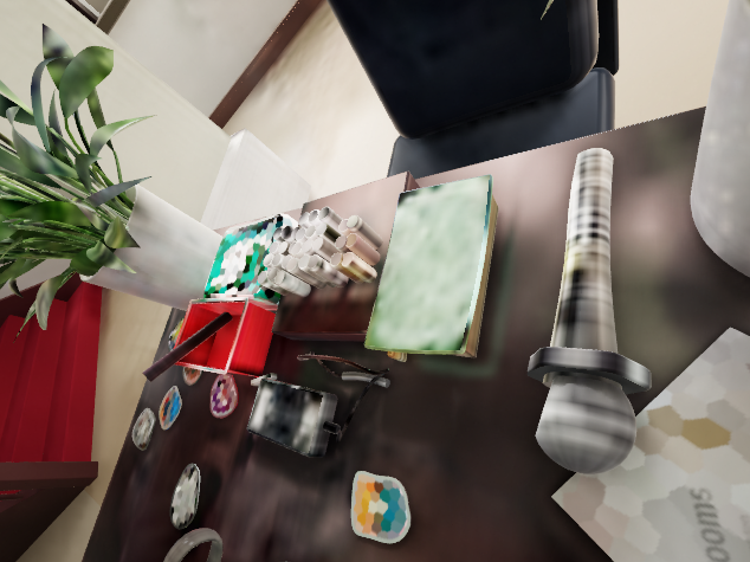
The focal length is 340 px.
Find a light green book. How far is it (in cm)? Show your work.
Position in the image: (415, 292)
Edges: (386, 255), (489, 270)
Apparent size = √((489 - 386)² + (270 - 255)²) = 104 px
Real size ≈ 9.2 cm
Depth = focal length · real size / apparent size = 340 · 9.2 / 104 = 30.1 cm
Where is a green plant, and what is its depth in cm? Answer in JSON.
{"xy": [142, 251], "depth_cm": 47.4}
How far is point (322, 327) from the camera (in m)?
0.352
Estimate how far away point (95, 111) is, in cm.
53.1
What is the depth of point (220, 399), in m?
0.464
